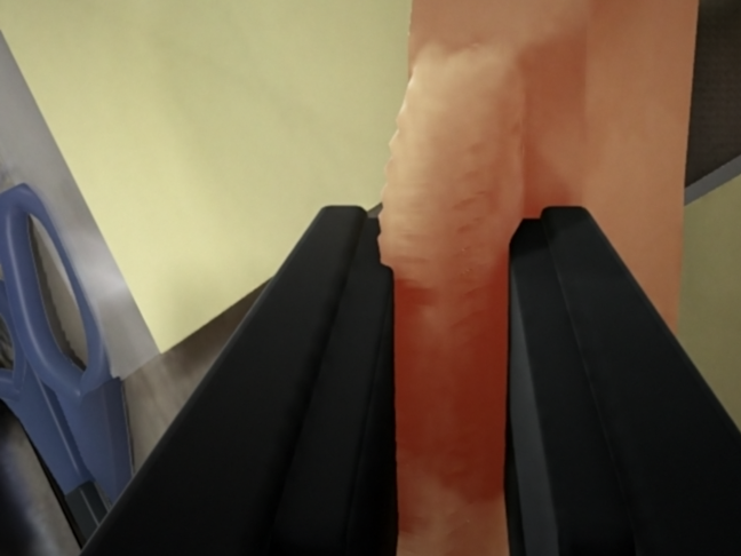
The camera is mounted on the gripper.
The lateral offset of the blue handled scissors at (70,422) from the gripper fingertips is 12.0 cm to the left.
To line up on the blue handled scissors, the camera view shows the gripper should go down.
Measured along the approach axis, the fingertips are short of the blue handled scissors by 16.5 cm.
